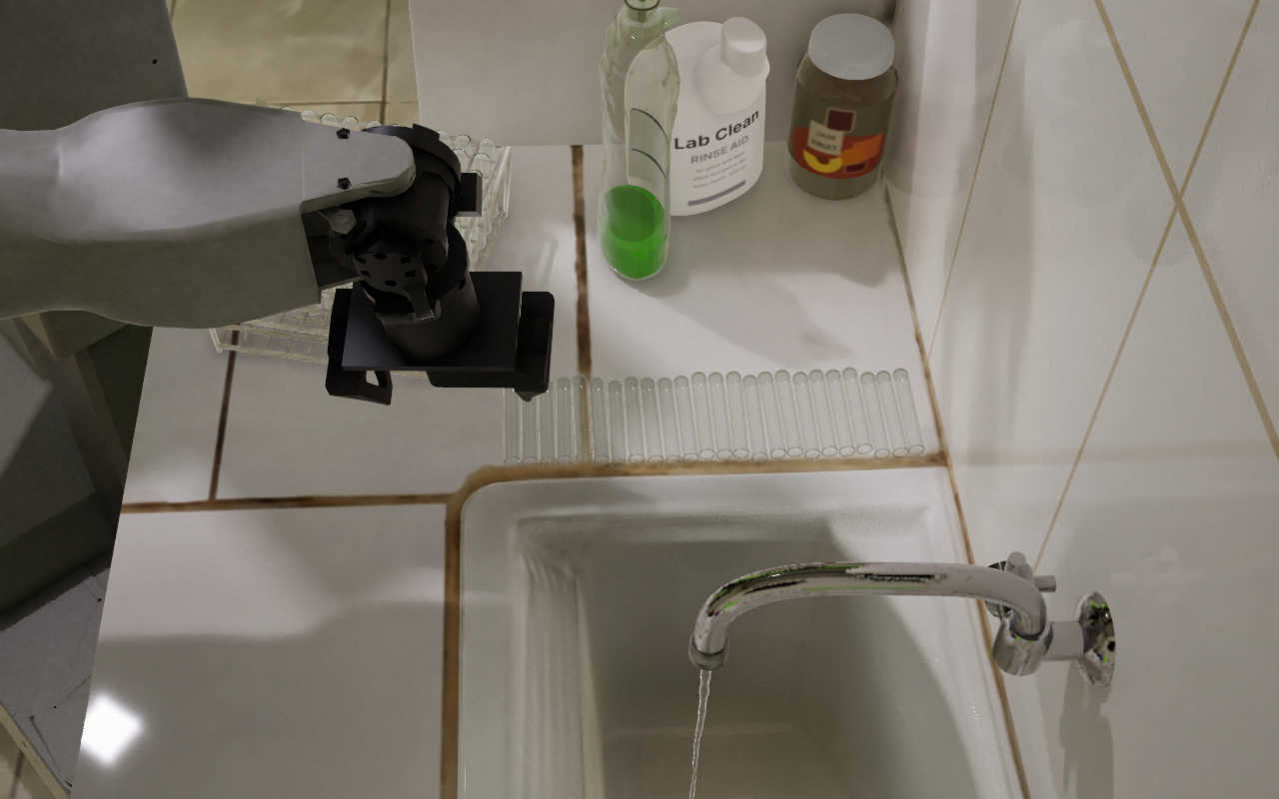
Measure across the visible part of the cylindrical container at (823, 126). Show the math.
Real span ~ 7.5 cm
Edges: (789, 121), (887, 136)
Span in the image = sqrt((887 - 789)**2 + (136 - 121)**2) = 99 px
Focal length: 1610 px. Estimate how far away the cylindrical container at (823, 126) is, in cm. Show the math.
Depth = focal length * real span / span in the image = 1610 * 7.5 / 99 = 122.0 cm
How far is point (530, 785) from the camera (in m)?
0.937
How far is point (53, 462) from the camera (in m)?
1.727
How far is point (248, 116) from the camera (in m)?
0.813
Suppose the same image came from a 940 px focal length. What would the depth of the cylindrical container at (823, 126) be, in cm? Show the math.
Depth = focal length * real span / span in the image = 940 * 7.5 / 99 = 71.2 cm
